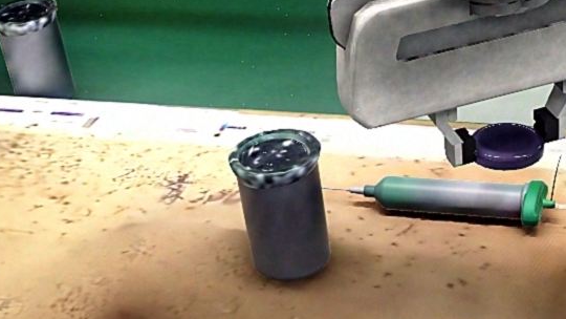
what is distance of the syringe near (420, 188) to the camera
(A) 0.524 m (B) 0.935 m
B
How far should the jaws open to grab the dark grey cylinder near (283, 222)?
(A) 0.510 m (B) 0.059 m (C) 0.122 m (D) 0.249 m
B
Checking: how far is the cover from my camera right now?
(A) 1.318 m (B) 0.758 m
B
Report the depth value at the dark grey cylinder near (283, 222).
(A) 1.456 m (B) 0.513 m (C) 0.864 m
C
